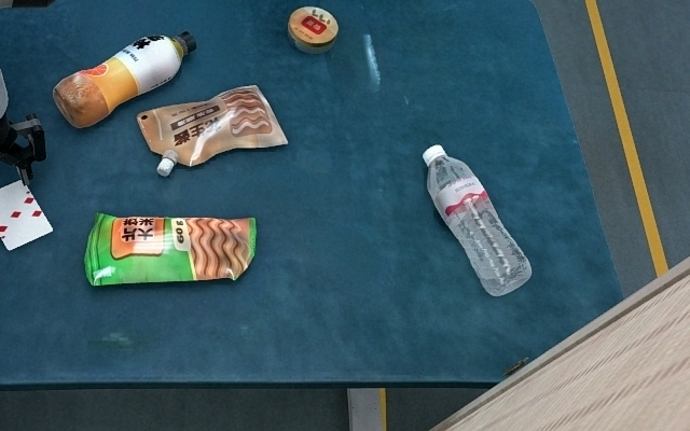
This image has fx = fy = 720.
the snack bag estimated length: 19.8cm
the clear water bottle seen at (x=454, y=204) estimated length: 20.6cm
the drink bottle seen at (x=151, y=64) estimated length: 19.6cm
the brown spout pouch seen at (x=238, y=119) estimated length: 17.6cm
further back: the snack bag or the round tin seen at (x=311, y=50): the round tin
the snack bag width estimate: 7.7cm
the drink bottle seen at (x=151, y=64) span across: 5.9cm
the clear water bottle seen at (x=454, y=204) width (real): 6.2cm
